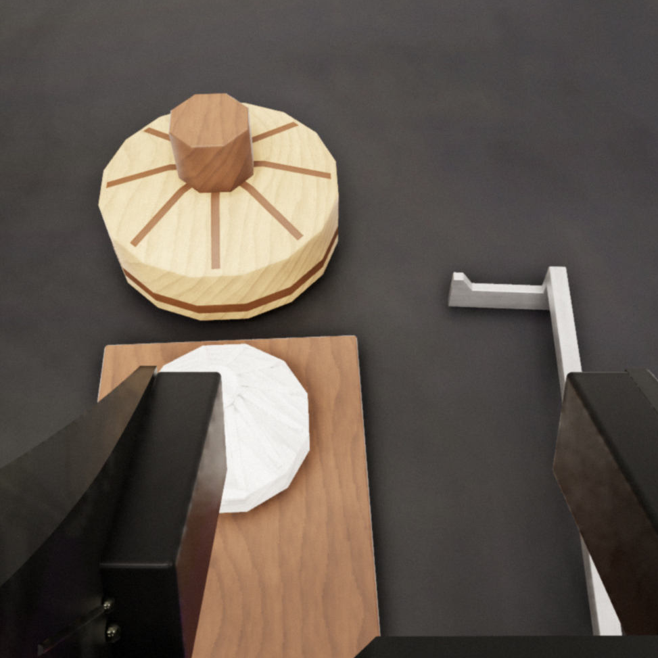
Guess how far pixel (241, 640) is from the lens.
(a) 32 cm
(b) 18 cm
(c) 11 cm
b
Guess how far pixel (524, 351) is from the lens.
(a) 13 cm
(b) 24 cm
b
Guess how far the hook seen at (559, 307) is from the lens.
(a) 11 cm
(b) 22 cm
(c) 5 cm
b
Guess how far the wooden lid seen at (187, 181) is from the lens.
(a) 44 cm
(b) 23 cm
b
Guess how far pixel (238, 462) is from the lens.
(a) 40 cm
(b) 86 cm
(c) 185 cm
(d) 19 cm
d
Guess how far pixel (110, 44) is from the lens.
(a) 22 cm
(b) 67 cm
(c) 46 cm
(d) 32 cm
d
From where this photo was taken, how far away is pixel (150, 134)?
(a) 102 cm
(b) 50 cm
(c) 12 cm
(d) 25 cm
d
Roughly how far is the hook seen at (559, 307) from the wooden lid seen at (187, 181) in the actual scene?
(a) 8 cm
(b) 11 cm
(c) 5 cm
b
